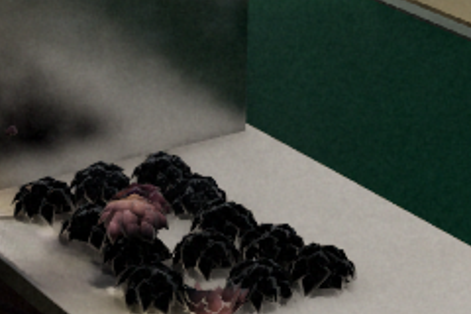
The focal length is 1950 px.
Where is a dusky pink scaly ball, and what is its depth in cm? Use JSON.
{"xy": [128, 222], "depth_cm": 169.6}
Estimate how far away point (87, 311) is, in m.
1.65
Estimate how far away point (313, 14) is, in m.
2.44
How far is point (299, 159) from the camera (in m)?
1.98
